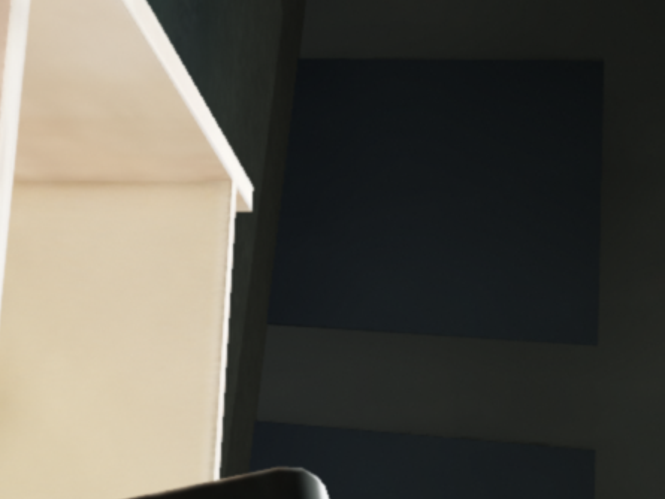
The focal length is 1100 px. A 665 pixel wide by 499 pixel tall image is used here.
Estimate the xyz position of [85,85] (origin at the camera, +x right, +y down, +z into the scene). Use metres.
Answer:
(-0.143, -0.095, 0.634)

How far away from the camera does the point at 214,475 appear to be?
76.3cm

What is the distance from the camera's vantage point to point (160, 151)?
2.456ft

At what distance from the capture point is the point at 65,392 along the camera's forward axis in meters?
0.786

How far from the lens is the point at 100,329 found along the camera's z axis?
795mm

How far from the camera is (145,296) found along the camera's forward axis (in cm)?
79.7

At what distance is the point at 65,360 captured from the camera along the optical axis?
2.596 ft

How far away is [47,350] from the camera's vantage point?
2.606 ft

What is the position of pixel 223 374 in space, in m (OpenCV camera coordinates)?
(-0.079, 0.090, 0.789)

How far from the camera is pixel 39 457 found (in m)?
0.776

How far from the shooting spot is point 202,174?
79.6 centimetres
